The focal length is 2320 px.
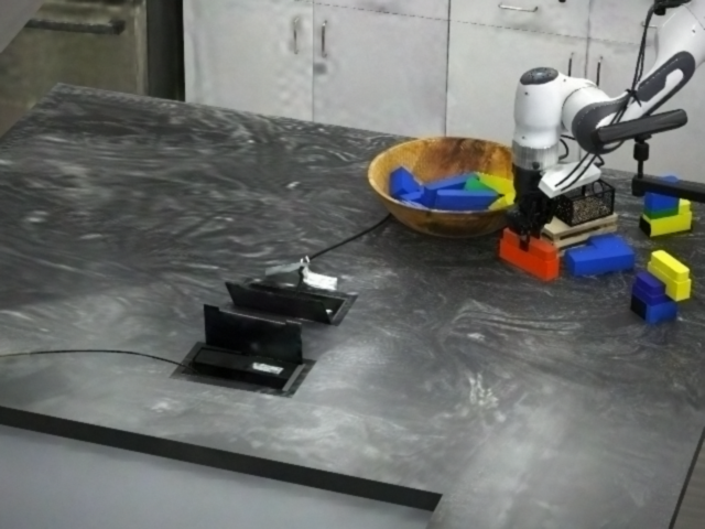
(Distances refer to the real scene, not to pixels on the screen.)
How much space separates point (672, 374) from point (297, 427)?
2.320ft

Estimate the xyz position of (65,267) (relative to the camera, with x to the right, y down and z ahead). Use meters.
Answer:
(-0.560, 0.005, 4.537)

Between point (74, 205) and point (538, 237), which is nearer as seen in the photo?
point (538, 237)

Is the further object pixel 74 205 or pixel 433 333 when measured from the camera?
pixel 74 205

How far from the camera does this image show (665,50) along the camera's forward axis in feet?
13.93

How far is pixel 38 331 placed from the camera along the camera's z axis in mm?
4317

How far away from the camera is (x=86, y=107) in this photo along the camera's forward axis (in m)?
5.19

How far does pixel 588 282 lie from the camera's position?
452.7 cm

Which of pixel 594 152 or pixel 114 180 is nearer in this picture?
pixel 594 152

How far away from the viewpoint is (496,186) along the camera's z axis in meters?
4.75

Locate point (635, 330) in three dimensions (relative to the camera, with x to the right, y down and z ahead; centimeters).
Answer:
(53.1, 12.3, 436.8)

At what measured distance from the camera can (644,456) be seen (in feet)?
13.07

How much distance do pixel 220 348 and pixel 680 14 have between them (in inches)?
41.14

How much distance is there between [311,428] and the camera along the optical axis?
13.260ft

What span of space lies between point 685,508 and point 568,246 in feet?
3.82

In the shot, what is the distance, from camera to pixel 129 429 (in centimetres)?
402.5

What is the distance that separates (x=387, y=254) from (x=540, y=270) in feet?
1.19
